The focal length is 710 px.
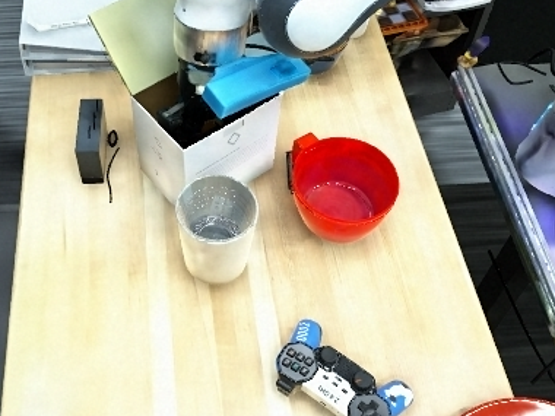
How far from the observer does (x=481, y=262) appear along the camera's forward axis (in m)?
2.151

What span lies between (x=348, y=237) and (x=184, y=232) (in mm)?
224

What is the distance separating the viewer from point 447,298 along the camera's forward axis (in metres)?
0.932

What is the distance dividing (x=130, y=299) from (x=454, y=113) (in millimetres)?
1854

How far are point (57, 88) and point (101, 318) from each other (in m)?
0.408

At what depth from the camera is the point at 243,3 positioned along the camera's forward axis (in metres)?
0.774

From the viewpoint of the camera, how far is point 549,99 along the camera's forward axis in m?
1.455

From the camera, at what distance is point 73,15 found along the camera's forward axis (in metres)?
1.099

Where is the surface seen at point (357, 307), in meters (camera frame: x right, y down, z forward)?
(0.098, 0.123, 0.913)

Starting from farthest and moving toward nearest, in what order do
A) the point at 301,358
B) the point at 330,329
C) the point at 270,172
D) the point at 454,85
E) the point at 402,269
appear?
the point at 454,85 > the point at 270,172 > the point at 402,269 > the point at 330,329 > the point at 301,358

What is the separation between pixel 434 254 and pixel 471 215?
133.8cm

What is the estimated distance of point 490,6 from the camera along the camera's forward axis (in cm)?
212.4

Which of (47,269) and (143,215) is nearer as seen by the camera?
(47,269)

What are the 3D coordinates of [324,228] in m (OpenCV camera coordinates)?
(0.059, 0.025, 0.914)

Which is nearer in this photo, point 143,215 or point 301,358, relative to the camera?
point 301,358

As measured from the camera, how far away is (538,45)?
2.241m

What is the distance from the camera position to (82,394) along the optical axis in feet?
2.676
